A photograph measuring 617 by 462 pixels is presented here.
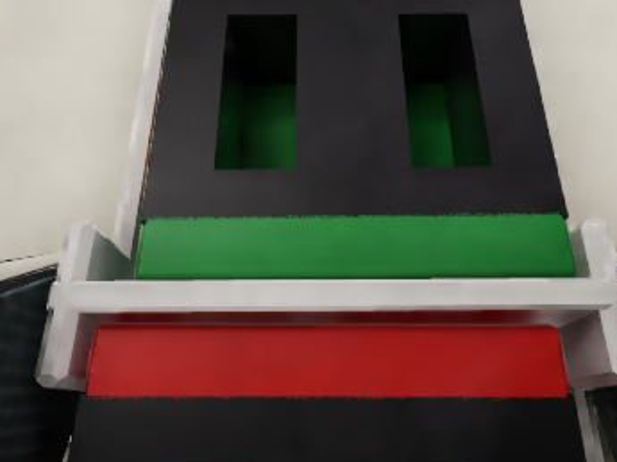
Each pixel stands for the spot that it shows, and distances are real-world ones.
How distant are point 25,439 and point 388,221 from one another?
0.040 m

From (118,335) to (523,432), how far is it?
3.9 cm

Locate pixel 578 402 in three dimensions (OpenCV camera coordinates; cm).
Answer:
(2.9, 1.8, 6.1)

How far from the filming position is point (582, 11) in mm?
96

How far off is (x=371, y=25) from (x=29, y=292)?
4.8 centimetres

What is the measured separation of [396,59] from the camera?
65 millimetres

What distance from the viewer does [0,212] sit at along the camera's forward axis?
0.085m

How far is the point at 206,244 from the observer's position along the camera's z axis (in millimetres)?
58

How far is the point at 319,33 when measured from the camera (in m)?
0.066

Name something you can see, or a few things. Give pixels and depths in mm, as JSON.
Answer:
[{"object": "black slotted block", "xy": [390, 385], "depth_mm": 53}]

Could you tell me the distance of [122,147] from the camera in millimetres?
89

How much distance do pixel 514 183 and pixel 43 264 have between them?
0.166 ft

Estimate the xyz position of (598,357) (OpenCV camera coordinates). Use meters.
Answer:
(0.028, 0.012, 0.054)

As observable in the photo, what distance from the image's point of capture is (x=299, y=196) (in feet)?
0.194

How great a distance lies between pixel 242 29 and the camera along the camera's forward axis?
0.070 m
